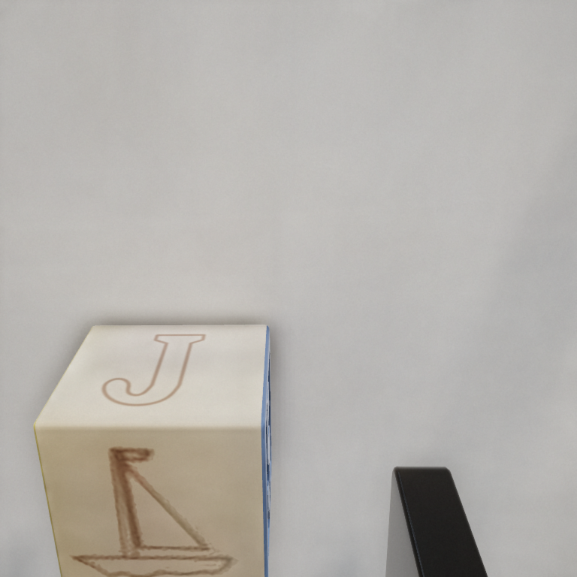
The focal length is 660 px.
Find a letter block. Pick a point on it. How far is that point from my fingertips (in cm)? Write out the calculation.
Where the fingertips would meet: at (172, 502), depth ≈ 9.2 cm
Letter block: at (132, 451), depth ≈ 8.7 cm
Ahead = object depth − fingertip depth = 8.7 − 9.2 = -0.5 cm
Right of the fingertips ≈ -0.4 cm
Down from the fingertips ≈ -0.8 cm
Total distance = √(ahead² + right² + down²) = √((-0.5)² + (-0.4)² + (-0.8)²) = 1.0 cm
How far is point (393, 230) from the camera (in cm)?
10.7
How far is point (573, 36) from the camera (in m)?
0.095
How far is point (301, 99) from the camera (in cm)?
9.9
